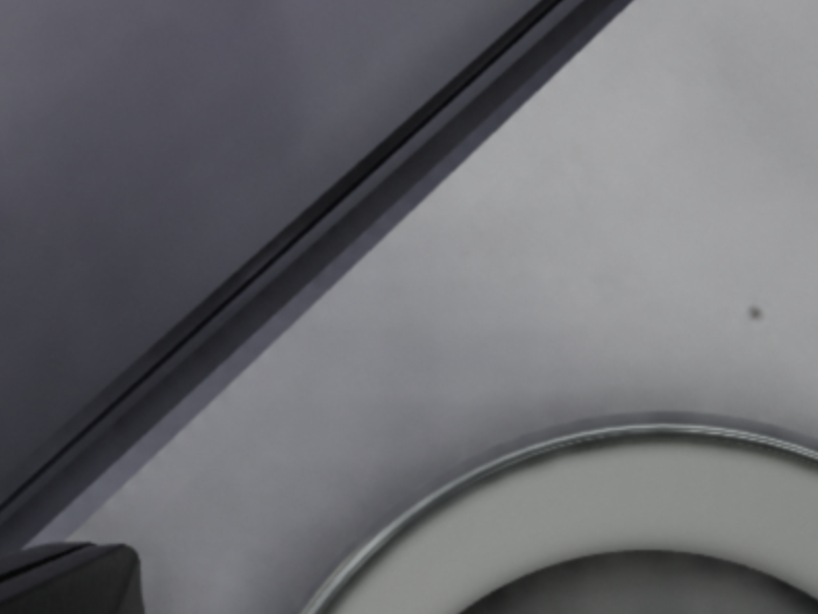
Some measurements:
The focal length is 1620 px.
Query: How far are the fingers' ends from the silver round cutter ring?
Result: 15 mm
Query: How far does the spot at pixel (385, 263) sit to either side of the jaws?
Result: Left: 26 mm
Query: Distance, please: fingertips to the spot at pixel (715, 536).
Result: 32 mm
